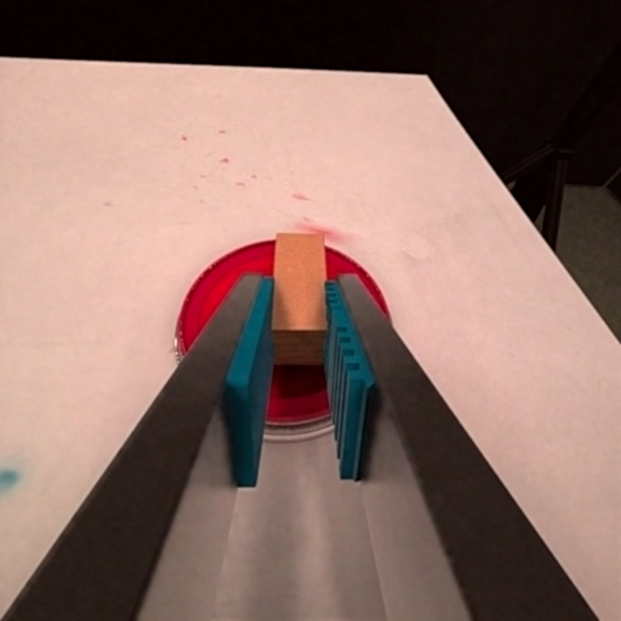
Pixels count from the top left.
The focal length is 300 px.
[request] What's the length of the vector from pixel (x=510, y=295) to the wooden block stamp at (x=306, y=264)? Use a full sentence.
[reply] The distance from pixel (x=510, y=295) to the wooden block stamp at (x=306, y=264) is 0.109m.
[request] Estimate how far from the lens pixel (x=428, y=427) is. Use a full sentence.
[reply] Pixel (x=428, y=427) has a depth from the camera of 0.032m.
[request] Estimate depth: the wooden block stamp at (x=306, y=264). Use a full sentence.
[reply] The depth at the wooden block stamp at (x=306, y=264) is 0.086m.
[request] Tell me how far into the scene pixel (x=371, y=605) sits, measured from the camera. Use a full sentence.
[reply] Pixel (x=371, y=605) is at a depth of 0.078m.
[request] At what distance from the camera does pixel (x=236, y=293) appear? Use a full sentence.
[reply] The camera sees pixel (x=236, y=293) at a depth of 0.066m.
[request] need distance pixel (x=371, y=605) to pixel (x=236, y=293)
Use a full sentence.
[reply] Going straight from pixel (x=371, y=605) to pixel (x=236, y=293) covers 0.087m.
[request] How far into the scene is pixel (x=122, y=337), counting from the camera? Use a full sentence.
[reply] The distance from the camera to pixel (x=122, y=337) is 0.117m.
